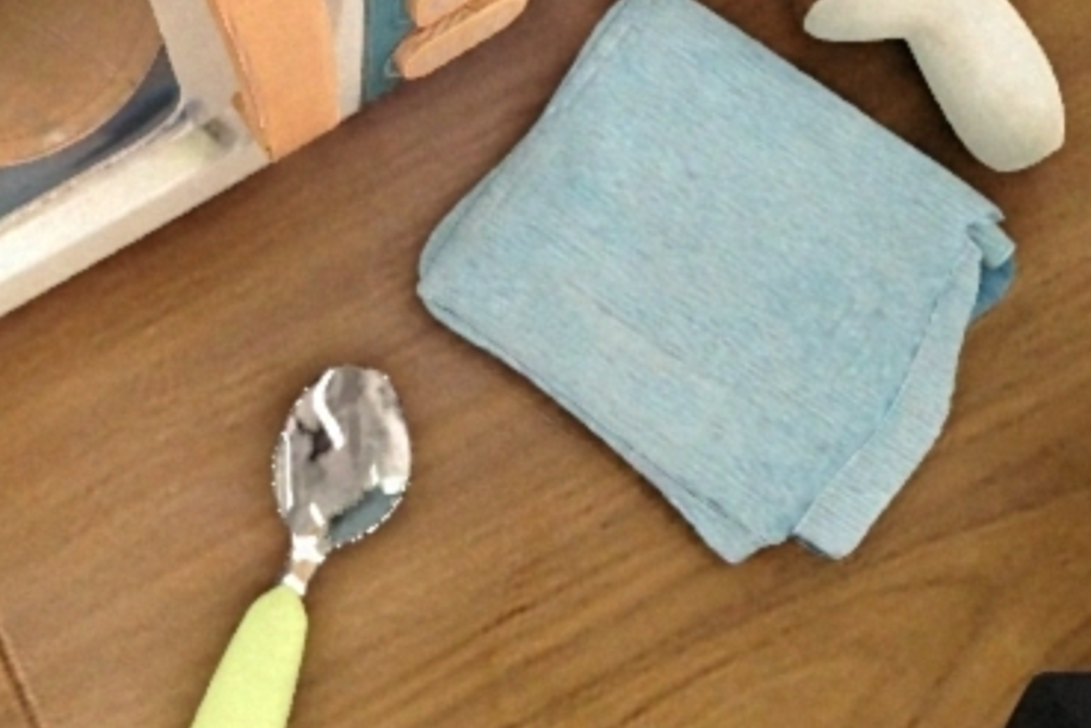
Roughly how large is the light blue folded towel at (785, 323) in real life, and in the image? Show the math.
Physical size ≈ 12.4 cm
Edges: (535, 124), (933, 441)
Size in the image = √((933 − 535)² + (441 − 124)²) = 509 px
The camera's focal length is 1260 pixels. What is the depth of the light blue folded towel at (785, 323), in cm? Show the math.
Distance = focal length × physical size / size in the image = 1260 × 12.4 / 509 = 30.7 cm
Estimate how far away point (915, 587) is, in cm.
29.9
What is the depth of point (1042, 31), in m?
0.33
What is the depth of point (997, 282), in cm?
31.4
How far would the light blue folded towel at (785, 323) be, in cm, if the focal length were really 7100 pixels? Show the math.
Distance = focal length × physical size / size in the image = 7100 × 12.4 / 509 = 173.0 cm
